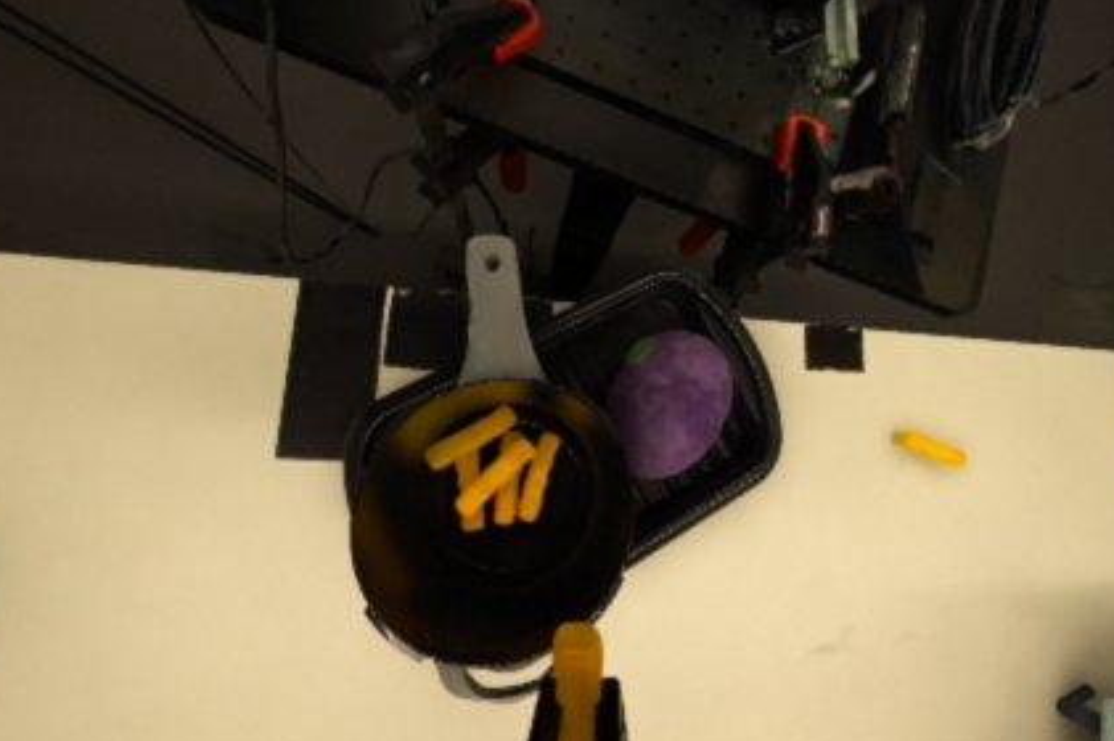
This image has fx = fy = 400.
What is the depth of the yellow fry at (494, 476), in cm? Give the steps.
True span ~ 5.3 cm
Edge pixels: (459, 510), (531, 442)
Span in pixels = sqrt((531 - 459)**2 + (510 - 442)**2) = 99 px
Depth = focal length * true span / span in pixels = 400 * 5.3 / 99 = 21.4 cm
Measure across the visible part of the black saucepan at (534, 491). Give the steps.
True span ~ 11.4 cm
Edge pixels: (389, 424), (632, 537)
Span in pixels = sqrt((632 - 389)**2 + (537 - 424)**2) = 268 px
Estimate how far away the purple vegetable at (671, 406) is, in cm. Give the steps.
True span ~ 6.3 cm
Edge pixels: (615, 378), (719, 430)
Span in pixels = sqrt((719 - 615)**2 + (430 - 378)**2) = 116 px
Depth = focal length * true span / span in pixels = 400 * 6.3 / 116 = 21.7 cm
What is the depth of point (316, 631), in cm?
22.9
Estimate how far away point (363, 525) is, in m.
0.163
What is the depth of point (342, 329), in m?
0.243
